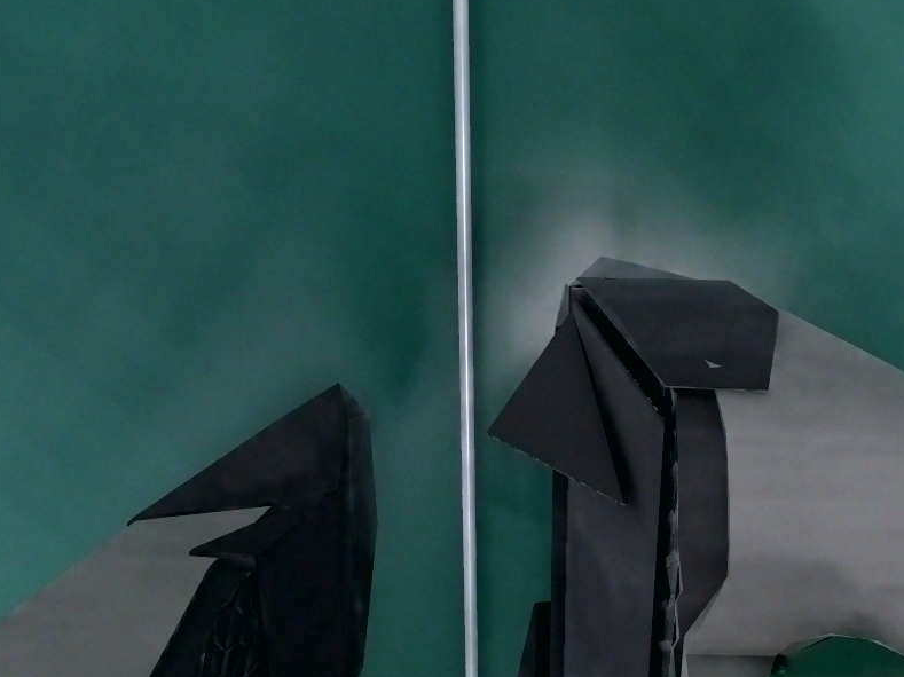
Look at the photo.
Query: How much approach distance remains between the fingertips and the rod at pixel (463, 57)?
Result: Roughly 0.4 inches.
Query: Gripper aimed at the rod at pixel (463, 57), within 0.93 inches? Yes or no?
Result: No.
Query: Suppose you drive the end effector forward by 0.9 inches. Would you still come up short of the spot at (470, 658)? Yes or no?
Result: No.
